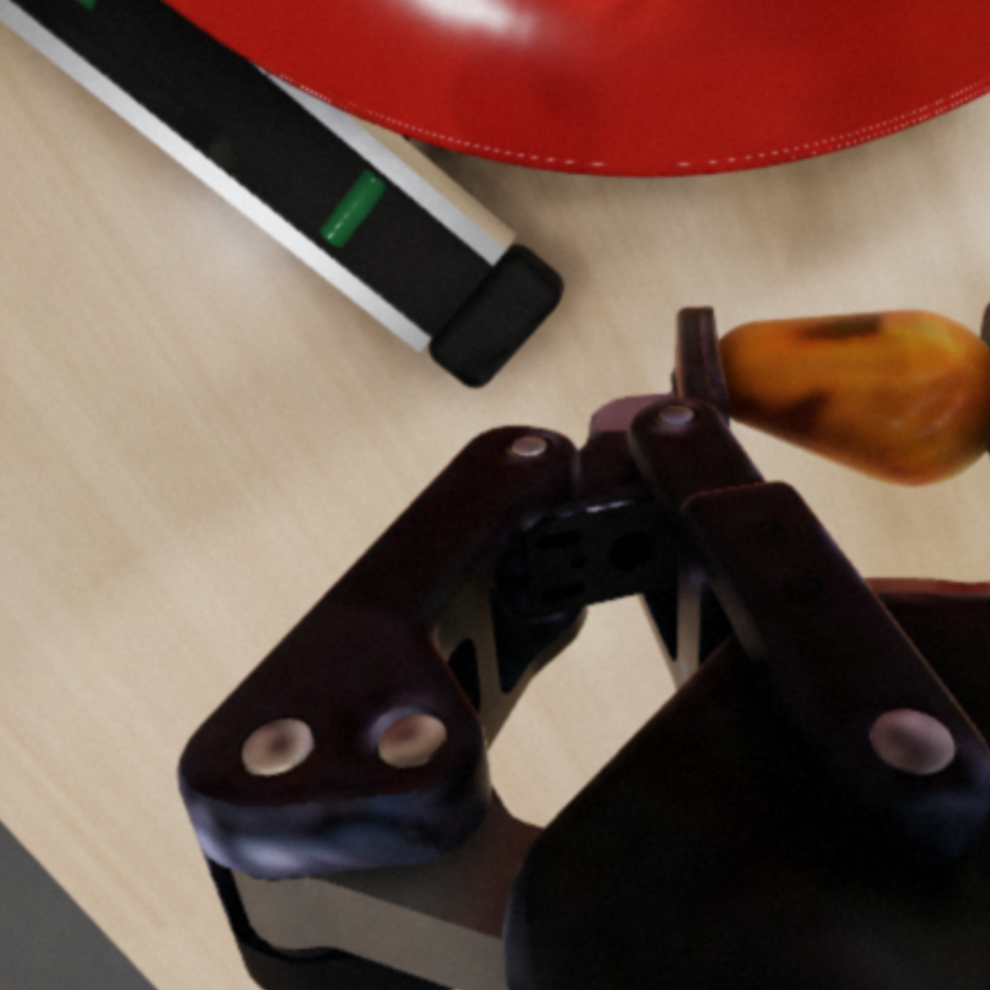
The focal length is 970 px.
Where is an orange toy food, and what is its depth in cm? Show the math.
Pixel: (800, 393)
Edge pixels: (858, 312), (866, 477)
Size in pixels = sqrt((866 - 858)^2 + (477 - 312)^2) = 165 px
True size ≈ 2.6 cm
Distance from the camera = focal length * true size / size in pixels = 970 * 2.6 / 165 = 15.3 cm
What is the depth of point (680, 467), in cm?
11.0
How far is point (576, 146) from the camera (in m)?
0.176
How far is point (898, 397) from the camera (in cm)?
14.3
